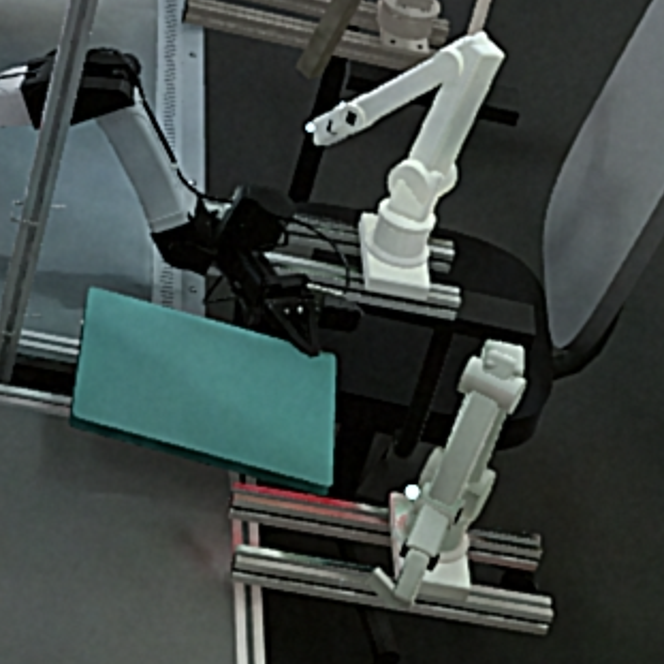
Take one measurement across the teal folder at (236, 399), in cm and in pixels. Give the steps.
Real size ≈ 31.2 cm
Endpoints: (77, 355), (332, 426)
Apparent size = √((332 - 77)² + (426 - 355)²) = 265 px
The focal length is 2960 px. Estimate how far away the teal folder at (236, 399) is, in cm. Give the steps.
Depth = focal length · real size / apparent size = 2960 · 31.2 / 265 = 348.5 cm
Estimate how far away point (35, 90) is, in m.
3.533
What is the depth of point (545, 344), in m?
4.283
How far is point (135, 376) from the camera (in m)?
3.431
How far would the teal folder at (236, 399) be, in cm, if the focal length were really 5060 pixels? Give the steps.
Depth = focal length · real size / apparent size = 5060 · 31.2 / 265 = 595.7 cm
